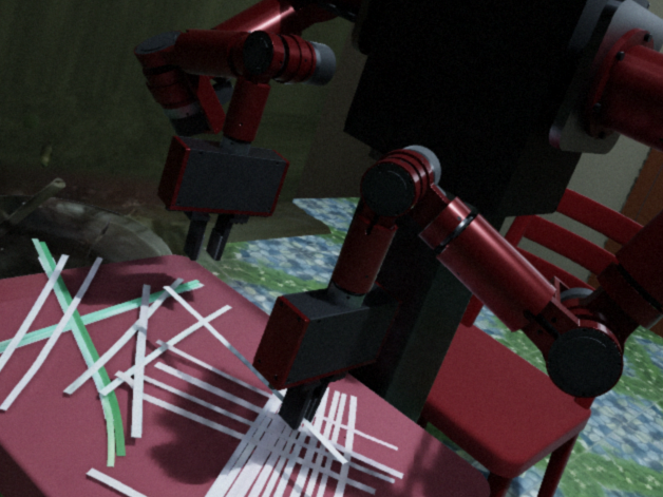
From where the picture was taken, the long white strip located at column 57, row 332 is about 89.7 cm away.
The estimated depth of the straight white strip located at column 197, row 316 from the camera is 89.3 cm.
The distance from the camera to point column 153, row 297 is 104.3 cm.
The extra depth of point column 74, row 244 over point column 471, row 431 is 61.3 cm.
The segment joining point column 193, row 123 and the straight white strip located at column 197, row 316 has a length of 35.7 cm.
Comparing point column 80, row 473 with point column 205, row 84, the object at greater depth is point column 205, row 84.
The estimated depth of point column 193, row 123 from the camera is 111.2 cm.
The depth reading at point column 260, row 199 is 95.9 cm.
